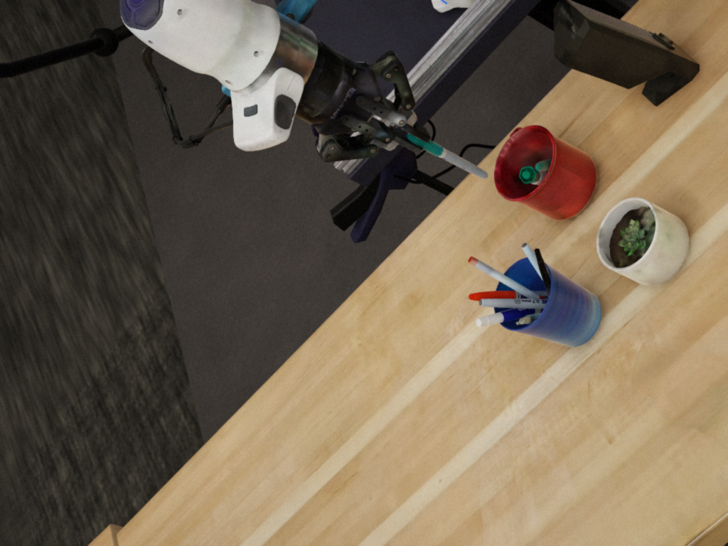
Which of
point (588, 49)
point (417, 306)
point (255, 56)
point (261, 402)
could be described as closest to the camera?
point (255, 56)

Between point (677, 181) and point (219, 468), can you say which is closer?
point (677, 181)

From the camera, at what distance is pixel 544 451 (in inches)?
70.50

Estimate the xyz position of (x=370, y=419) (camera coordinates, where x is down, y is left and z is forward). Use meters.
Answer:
(0.175, -0.007, 2.016)

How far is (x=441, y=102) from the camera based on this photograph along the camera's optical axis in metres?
2.213

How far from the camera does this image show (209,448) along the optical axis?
2.237 m

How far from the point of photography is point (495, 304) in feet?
5.743

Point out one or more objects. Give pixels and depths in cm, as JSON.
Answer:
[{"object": "white plant pot", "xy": [651, 252], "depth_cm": 169.8}, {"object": "marker", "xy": [453, 161], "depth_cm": 175.4}, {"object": "blue cup", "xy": [571, 306], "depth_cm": 174.8}, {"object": "red mug", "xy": [556, 200], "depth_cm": 183.3}]

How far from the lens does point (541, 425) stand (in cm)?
180.6

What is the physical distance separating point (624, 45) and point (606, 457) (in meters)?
0.425

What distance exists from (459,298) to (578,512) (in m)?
0.338

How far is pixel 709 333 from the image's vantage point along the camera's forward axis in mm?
1676

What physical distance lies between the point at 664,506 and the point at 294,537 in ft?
1.834

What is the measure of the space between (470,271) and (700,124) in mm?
339

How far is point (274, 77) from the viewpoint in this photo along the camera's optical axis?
1563 mm

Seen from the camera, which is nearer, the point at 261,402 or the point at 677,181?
the point at 677,181

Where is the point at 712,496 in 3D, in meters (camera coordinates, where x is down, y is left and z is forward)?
(0.215, -0.334, 1.612)

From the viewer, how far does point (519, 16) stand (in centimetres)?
214.8
